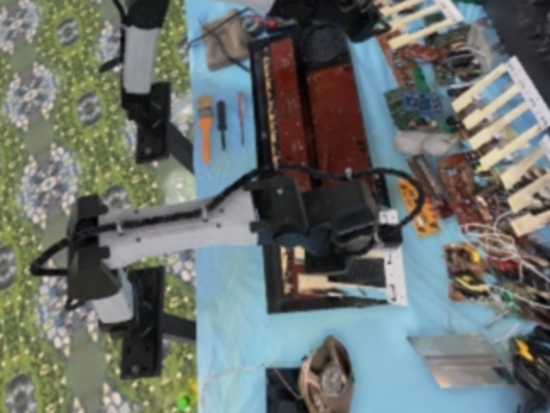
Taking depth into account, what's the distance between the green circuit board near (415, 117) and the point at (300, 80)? That's roughly 274 mm.
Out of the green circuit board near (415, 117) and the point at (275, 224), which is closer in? The point at (275, 224) is closer.
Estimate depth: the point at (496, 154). Somewhere near 843 mm.
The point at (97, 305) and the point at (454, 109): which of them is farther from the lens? I think the point at (454, 109).
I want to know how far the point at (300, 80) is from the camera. Estimated at 1071 mm.
